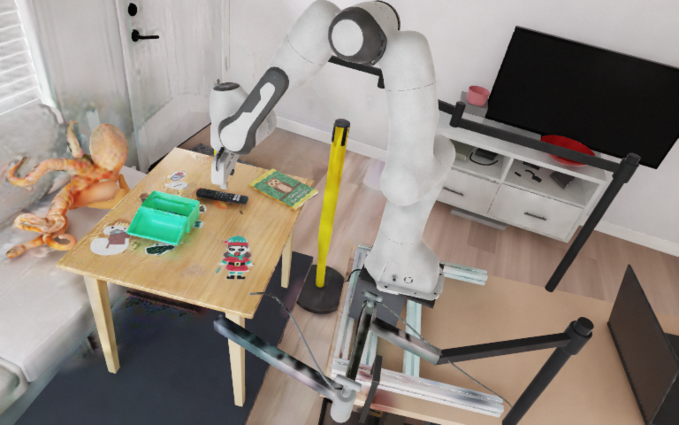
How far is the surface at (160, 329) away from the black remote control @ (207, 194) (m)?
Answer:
Roughly 0.54 meters.
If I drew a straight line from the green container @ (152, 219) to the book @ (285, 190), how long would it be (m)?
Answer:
Just about 0.41 meters.
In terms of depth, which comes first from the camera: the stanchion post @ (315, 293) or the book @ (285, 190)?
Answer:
The book is closer.
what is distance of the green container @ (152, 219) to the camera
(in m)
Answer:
Around 1.23 meters.
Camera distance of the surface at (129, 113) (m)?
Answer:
Around 2.68 meters.
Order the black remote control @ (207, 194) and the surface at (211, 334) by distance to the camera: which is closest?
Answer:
The black remote control @ (207, 194) is closer to the camera.
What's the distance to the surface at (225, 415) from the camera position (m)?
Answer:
Approximately 1.36 meters.
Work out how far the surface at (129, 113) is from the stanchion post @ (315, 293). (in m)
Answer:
Around 1.54 meters, point to point.
